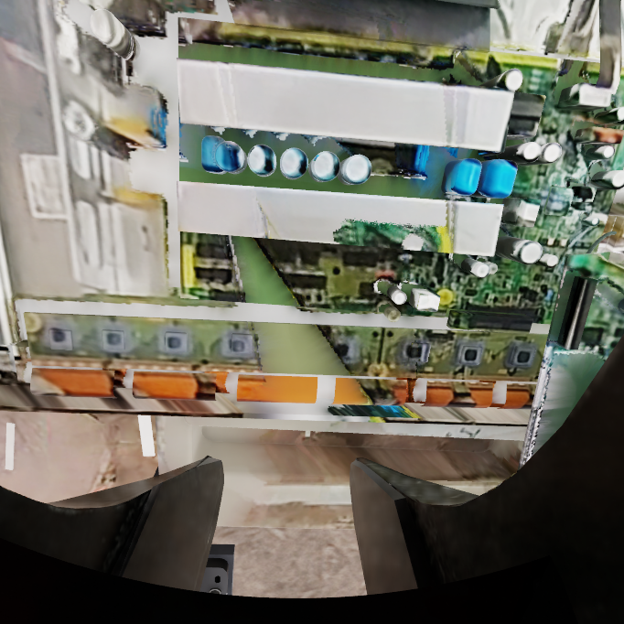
The distance from the camera to the spot at (516, 463) comes out to 39 centimeters.
How much farther the spot at (301, 480) is than the spot at (183, 356) from the camera: 11 centimeters.
The distance from the camera to the spot at (539, 298) minus the distance to the spot at (609, 316) comes out to 6 centimeters.
The image puts the spot at (24, 333) at a depth of 26 centimeters.
In this image, the depth of the spot at (608, 243) is roughly 28 centimeters.
Between the spot at (24, 333) and the spot at (608, 243), the distance is 45 centimeters.
The Euclidean distance from the spot at (301, 480) to the spot at (539, 298) measures 27 centimeters.
